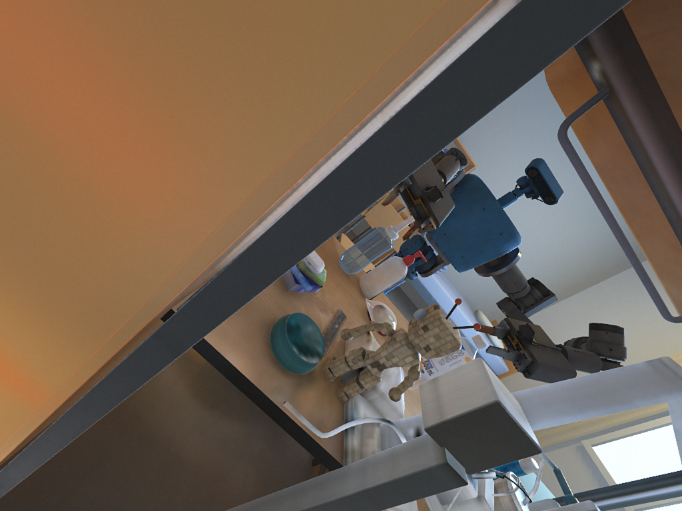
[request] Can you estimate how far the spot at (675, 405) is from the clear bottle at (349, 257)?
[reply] 57.7 centimeters.
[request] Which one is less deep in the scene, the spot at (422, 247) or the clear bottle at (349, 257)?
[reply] The clear bottle at (349, 257).
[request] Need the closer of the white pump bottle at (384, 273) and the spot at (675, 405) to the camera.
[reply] The spot at (675, 405).
